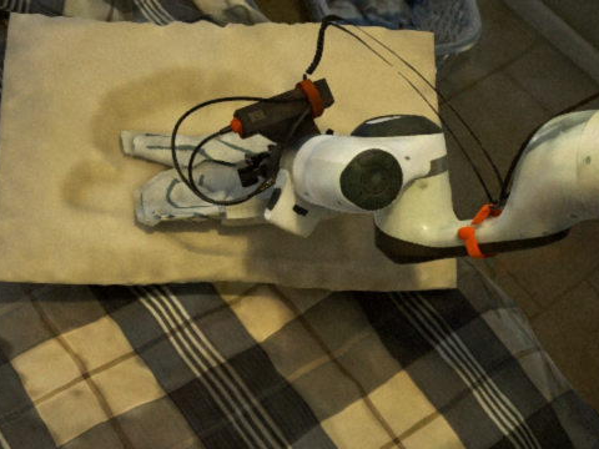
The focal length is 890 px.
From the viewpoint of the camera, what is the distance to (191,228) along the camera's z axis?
1.29 m

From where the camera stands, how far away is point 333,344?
1288mm

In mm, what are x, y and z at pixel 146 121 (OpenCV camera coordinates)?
(-235, -158, 1361)

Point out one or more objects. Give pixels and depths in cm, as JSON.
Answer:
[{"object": "laundry basket", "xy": [471, 9], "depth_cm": 229.5}]

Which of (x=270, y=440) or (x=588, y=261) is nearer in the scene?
(x=270, y=440)

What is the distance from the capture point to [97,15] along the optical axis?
156.1 centimetres

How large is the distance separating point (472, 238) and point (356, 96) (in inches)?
19.01

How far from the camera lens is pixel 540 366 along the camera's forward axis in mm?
1348

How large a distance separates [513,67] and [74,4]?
4.656ft

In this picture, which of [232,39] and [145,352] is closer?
[145,352]

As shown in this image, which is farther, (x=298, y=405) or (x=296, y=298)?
(x=296, y=298)

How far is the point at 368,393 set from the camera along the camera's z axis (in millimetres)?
1257

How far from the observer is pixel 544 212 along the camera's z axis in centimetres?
91.1

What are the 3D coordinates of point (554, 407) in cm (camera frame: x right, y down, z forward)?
(37.3, 26.7, 129.7)

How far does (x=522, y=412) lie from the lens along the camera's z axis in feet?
4.17

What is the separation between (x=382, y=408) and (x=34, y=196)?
0.57 metres

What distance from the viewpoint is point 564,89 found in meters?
2.52

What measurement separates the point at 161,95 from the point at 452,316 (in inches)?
22.07
